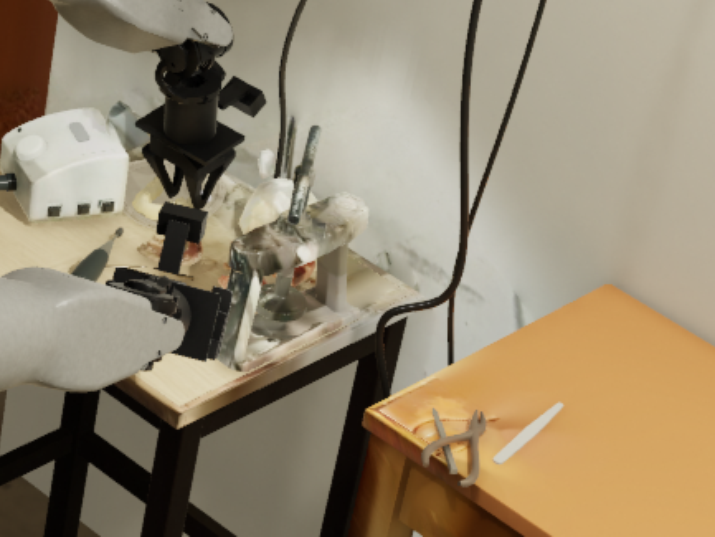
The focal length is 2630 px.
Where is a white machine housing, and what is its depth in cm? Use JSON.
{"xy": [38, 154], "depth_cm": 285.1}
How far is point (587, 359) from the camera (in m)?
2.595
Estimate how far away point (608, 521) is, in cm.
237.6
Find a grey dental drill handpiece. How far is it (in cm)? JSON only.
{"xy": [86, 268], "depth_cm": 275.3}
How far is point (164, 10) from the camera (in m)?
2.702
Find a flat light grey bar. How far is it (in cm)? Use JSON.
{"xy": [504, 455], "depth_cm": 243.1}
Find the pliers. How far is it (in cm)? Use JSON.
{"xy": [473, 435], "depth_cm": 243.4}
